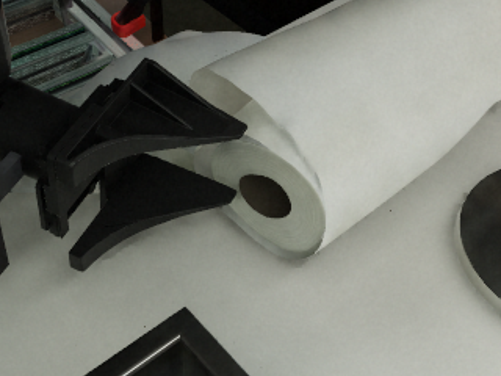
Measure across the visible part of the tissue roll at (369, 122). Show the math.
Real span: about 15.3 cm
Edges: (316, 17), (402, 188)
Span in pixels = sqrt((402 - 316)^2 + (188 - 17)^2) = 191 px
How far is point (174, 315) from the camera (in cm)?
55.9
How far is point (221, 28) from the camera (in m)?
2.25
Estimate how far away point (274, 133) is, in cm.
54.8
